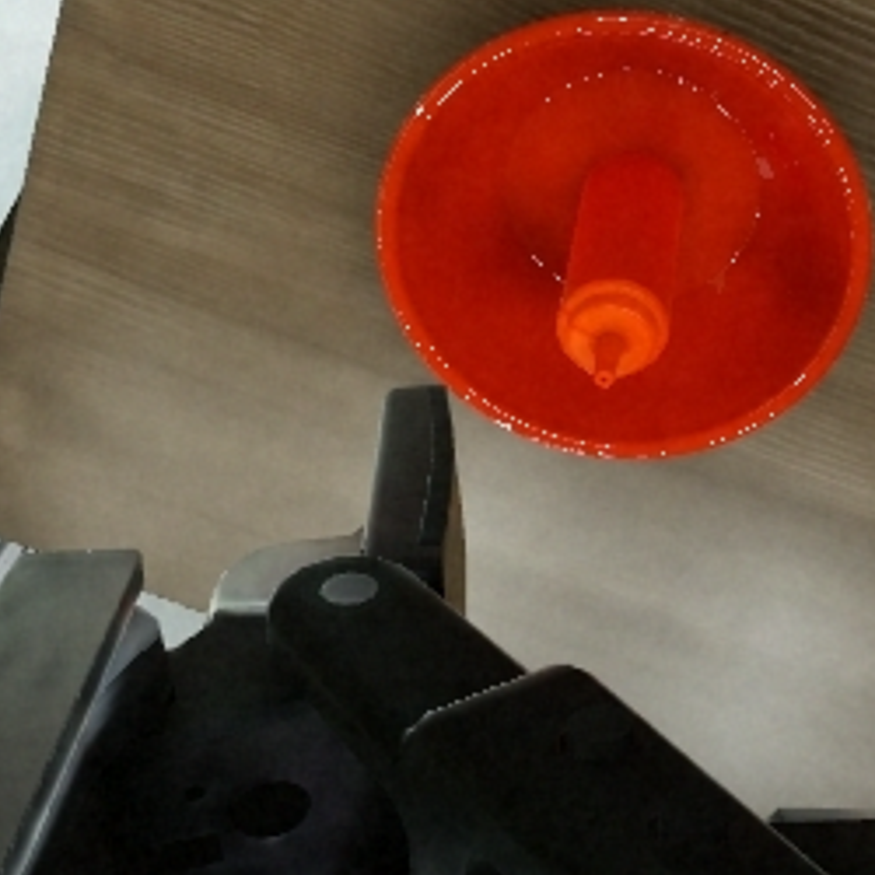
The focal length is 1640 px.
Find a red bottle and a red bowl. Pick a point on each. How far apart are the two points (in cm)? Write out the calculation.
Red bottle: at (607, 320), depth ~ 49.0 cm
Red bowl: at (750, 260), depth ~ 57.2 cm
Offset across the image ~ 6.0 cm
Depth offset = 57.2 - 49.0 = 8.2 cm
Straight-line distance = sqrt(offset across the image**2 + depth offset**2) = sqrt(6.0**2 + 8.2**2) = 10.2 cm
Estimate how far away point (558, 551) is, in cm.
65.8
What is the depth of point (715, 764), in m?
0.703
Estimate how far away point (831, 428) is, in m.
0.611
